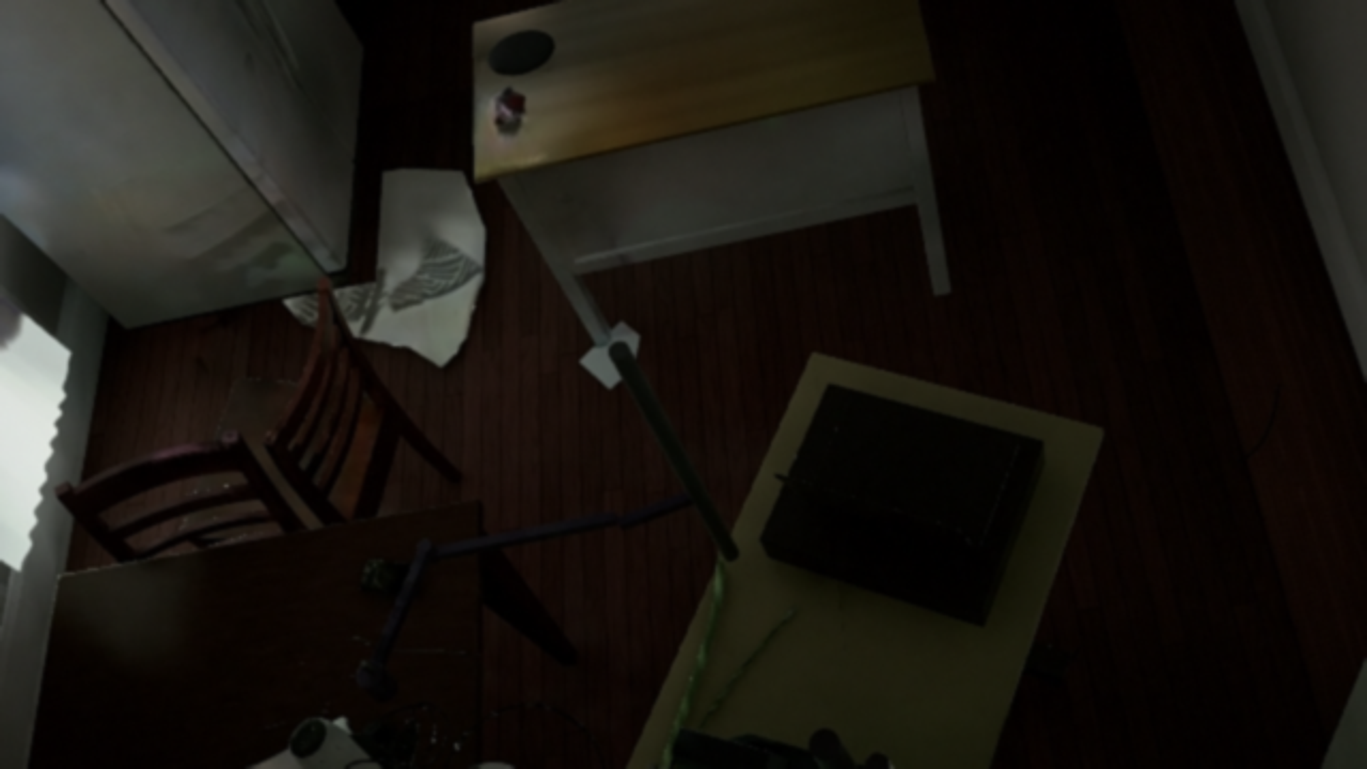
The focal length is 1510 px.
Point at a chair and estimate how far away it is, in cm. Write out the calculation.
Location: (112, 485)
Edges: (75, 519), (271, 479)
Size in pixels = √((271 − 75)² + (519 − 479)²) = 200 px
Real size ≈ 42.8 cm
Distance = focal length × real size / size in pixels = 1510 × 42.8 / 200 = 323.1 cm
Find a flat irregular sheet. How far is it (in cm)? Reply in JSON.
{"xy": [421, 317], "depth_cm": 441.1}
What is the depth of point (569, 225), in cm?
369.7
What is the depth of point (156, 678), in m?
3.150
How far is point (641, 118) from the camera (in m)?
3.409
